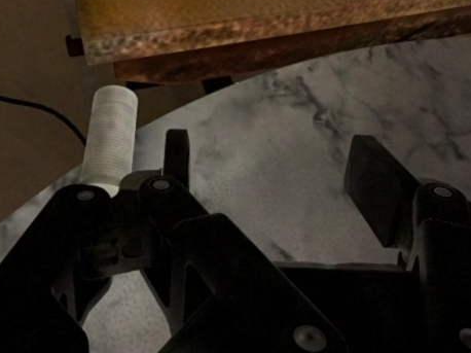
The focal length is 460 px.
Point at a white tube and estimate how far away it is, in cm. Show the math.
Location: (116, 161)
Endpoints: (88, 132), (133, 140)
Apparent size = √((133 − 88)² + (140 − 132)²) = 46 px
Real size ≈ 2.7 cm
Distance from the camera = focal length × real size / apparent size = 460 × 2.7 / 46 = 27.0 cm
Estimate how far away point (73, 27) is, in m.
0.495
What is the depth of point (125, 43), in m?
0.396
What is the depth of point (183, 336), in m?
0.077
